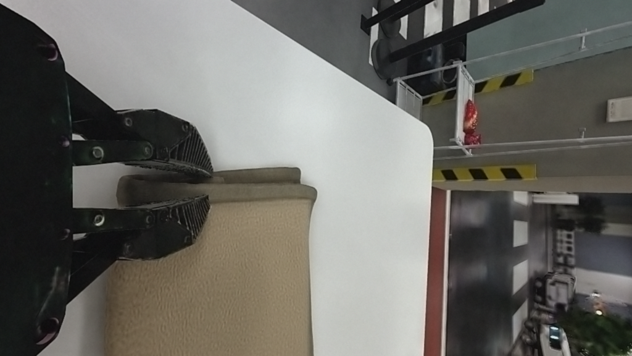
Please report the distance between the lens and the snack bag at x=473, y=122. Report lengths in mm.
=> 1653
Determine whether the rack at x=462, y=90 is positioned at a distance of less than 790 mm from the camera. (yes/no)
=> No.
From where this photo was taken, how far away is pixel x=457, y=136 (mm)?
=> 1565
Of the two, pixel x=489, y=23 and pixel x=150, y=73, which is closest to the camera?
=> pixel x=150, y=73
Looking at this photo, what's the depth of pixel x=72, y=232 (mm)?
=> 68
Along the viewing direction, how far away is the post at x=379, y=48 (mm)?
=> 1784
